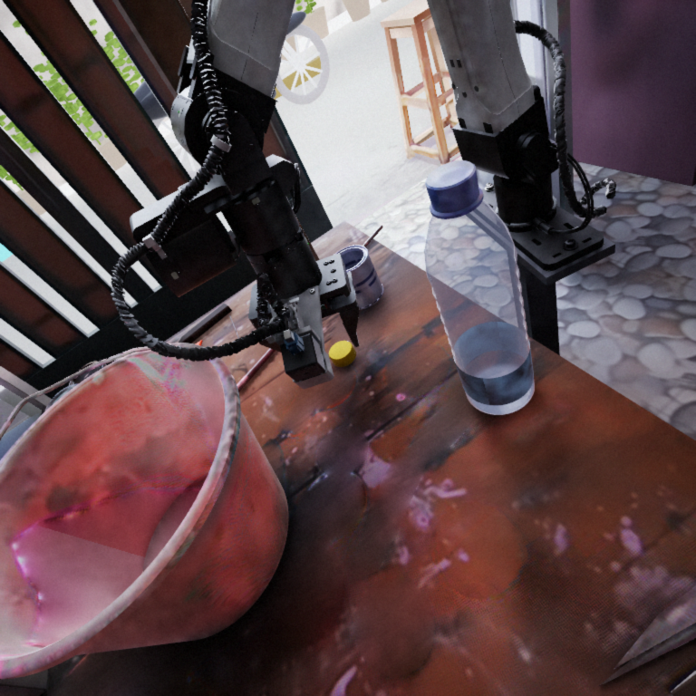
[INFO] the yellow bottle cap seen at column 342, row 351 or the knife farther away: The knife.
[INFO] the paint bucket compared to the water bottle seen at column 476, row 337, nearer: The water bottle.
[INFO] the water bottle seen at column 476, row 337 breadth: 5.9 cm.
